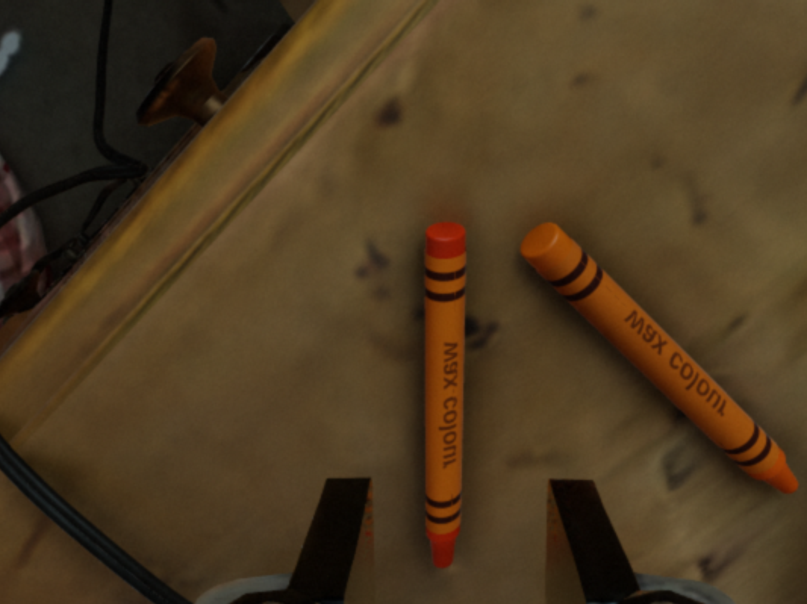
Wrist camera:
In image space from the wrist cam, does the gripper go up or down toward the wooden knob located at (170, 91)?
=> up
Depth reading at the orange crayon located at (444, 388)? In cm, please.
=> 19.1
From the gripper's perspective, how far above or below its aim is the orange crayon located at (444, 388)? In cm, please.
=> up: 0.9
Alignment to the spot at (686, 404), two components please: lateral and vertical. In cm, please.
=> right: 4.9, up: 0.4
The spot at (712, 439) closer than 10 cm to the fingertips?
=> yes
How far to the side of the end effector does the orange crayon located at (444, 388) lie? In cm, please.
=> left: 0.2
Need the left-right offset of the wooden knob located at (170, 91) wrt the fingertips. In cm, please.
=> left: 7.6
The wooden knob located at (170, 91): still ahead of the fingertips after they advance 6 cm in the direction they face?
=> yes
